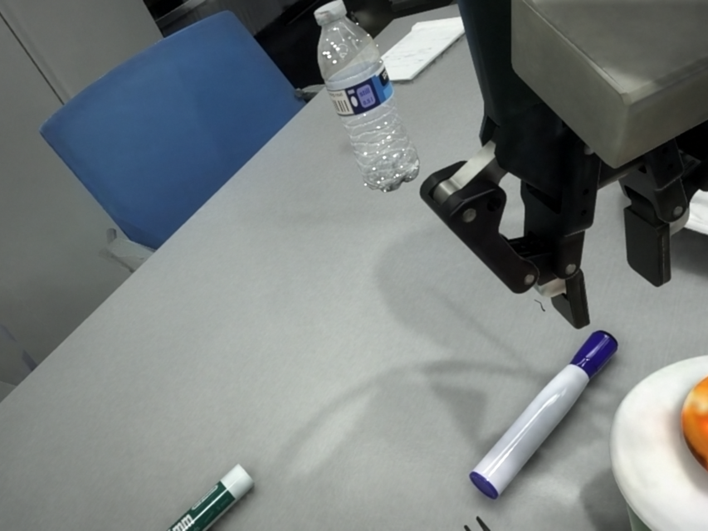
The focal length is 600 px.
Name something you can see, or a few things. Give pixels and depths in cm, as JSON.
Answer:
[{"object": "thick white marker", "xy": [531, 434], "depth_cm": 34.8}, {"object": "clear water bottle", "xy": [372, 106], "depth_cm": 59.8}, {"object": "green marker", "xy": [202, 518], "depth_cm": 39.0}, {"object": "white paper", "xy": [421, 36], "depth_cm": 103.3}]

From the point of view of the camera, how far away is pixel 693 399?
0.865ft

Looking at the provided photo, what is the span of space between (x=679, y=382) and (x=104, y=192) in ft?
3.212

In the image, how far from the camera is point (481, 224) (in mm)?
222

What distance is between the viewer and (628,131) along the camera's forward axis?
108mm

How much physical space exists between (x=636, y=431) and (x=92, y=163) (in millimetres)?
991

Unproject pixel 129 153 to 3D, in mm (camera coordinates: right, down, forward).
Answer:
(-404, -203, 1079)

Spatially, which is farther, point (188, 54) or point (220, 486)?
point (188, 54)

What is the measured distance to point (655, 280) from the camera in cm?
28.4

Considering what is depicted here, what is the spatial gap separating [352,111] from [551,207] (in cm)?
39.2

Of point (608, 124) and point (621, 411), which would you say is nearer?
point (608, 124)

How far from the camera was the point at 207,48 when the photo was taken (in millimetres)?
1155

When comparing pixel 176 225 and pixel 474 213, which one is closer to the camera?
pixel 474 213

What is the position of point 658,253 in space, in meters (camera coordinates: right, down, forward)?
(0.134, -0.005, 0.270)

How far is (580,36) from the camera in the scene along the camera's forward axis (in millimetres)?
109

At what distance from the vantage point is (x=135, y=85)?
109.2 cm

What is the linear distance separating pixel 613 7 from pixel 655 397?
0.220 m

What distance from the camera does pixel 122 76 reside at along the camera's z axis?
1.080 meters
